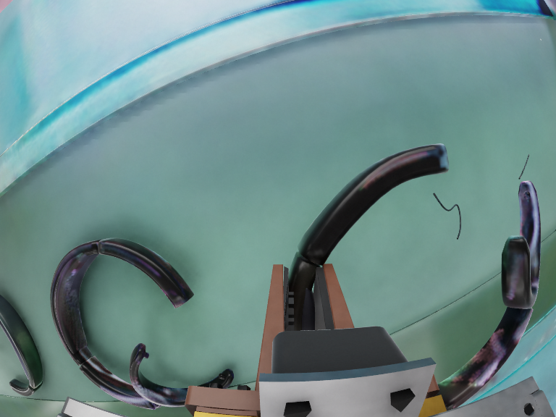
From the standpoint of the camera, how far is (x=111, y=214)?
0.216m

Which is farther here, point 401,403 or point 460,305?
point 460,305

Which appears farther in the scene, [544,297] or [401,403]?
[544,297]

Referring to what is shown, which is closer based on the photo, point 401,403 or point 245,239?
point 401,403

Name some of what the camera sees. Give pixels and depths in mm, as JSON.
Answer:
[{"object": "black band", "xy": [26, 347], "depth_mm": 203}]

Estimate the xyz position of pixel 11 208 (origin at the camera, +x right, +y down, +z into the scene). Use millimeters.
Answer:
(-311, 0, 216)

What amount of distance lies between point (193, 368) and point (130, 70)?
0.280 metres

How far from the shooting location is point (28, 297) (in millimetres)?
220

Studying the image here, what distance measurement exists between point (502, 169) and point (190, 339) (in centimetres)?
34.3

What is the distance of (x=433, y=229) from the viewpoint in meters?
0.215

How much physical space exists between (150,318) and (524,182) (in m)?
0.321

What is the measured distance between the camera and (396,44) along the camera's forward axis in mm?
209

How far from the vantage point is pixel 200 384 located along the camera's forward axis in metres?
0.215

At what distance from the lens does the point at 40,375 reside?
215 mm

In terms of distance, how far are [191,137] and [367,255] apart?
17.3 cm

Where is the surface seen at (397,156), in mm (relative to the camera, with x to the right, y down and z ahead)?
(55, -24, 117)

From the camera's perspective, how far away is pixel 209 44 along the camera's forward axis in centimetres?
20.1

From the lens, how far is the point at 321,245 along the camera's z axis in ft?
0.380
